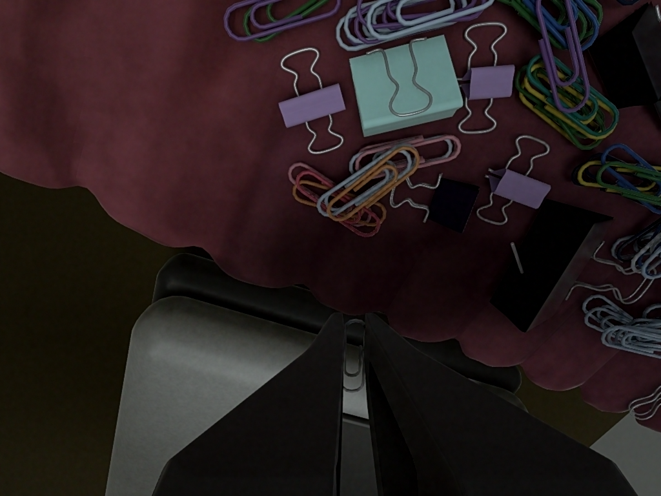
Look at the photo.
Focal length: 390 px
the teal paper clip @ [534, 58] camera range (centimetres) = 9.2
point-to-point distance the purple binder clip @ [522, 186]–the large black binder clip @ [553, 254] (centimetres) = 2.3
the purple binder clip @ [522, 186] depth from viewpoint (centimetres) = 10.7
the mint binder clip @ [429, 73] distance to camera (centimetres) = 9.6
dist the mint binder clip @ [429, 73] to the teal paper clip @ [534, 58] (centimetres) = 2.5
